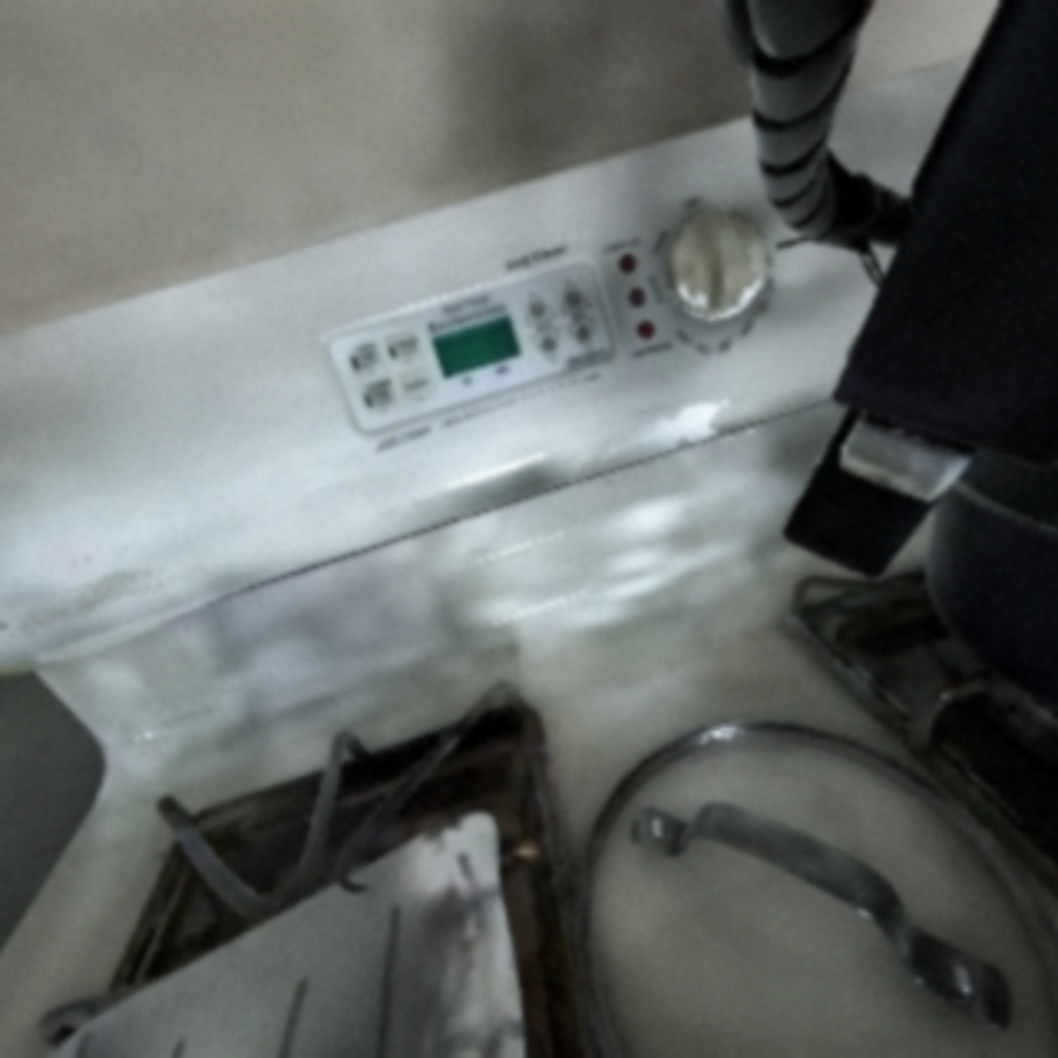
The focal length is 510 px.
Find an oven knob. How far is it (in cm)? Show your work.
Pixel: (732, 266)
Endpoints: (693, 313), (740, 218)
Span in the image = √((740 − 693)² + (313 − 218)²) = 106 px
Real span ≈ 5.4 cm
Depth = focal length × real span ÷ span in the image = 510 × 5.4 ÷ 106 = 26.0 cm
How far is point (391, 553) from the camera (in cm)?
35.0
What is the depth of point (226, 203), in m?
0.408
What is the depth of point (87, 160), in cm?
38.0
